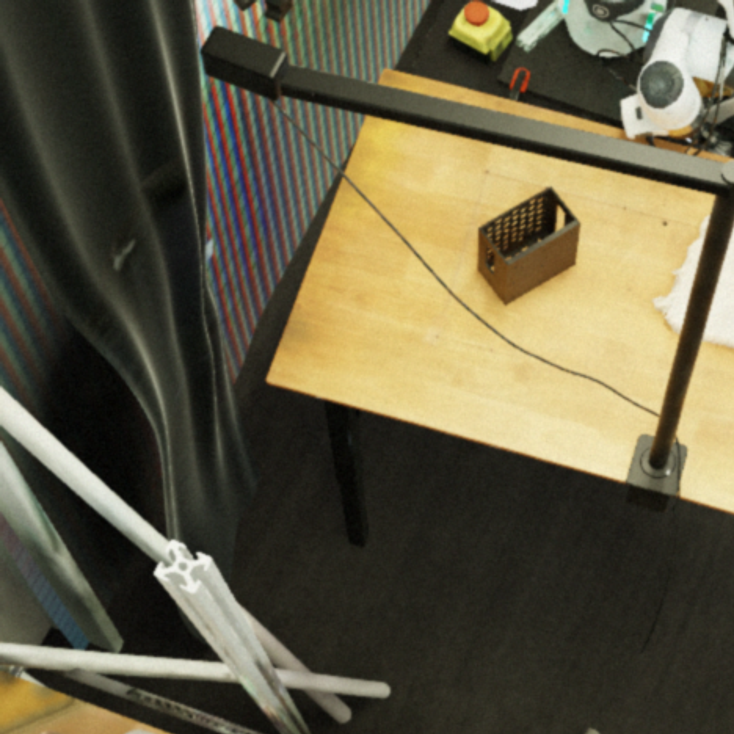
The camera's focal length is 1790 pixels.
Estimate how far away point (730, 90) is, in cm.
285.2
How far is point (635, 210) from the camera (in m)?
2.88
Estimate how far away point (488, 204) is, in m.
2.87
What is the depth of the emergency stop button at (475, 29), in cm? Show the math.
Real span ≈ 9.9 cm
Opposite edges: (456, 18), (506, 46)
Span in the image = √((506 - 456)² + (46 - 18)²) = 57 px
Depth = focal length × real span / span in the image = 1790 × 9.9 / 57 = 310.9 cm
